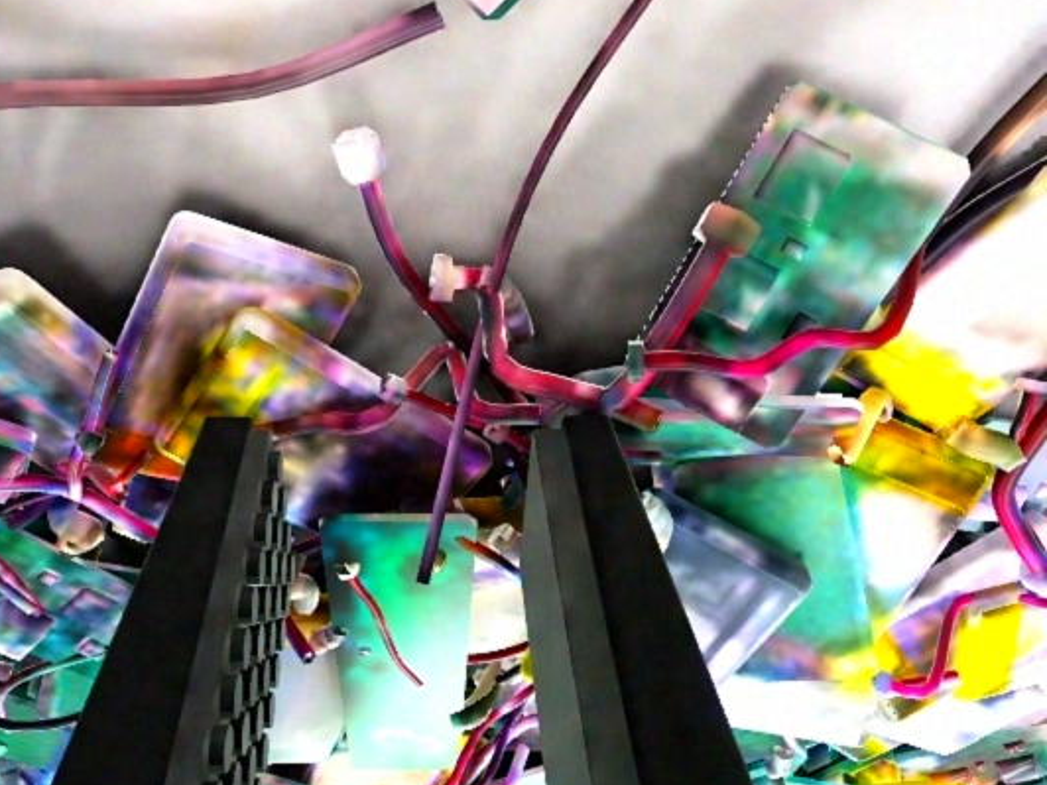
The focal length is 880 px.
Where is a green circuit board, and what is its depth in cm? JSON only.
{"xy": [439, 644], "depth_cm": 11.3}
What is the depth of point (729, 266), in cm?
8.3
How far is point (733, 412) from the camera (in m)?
0.09
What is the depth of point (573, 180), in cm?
9.3
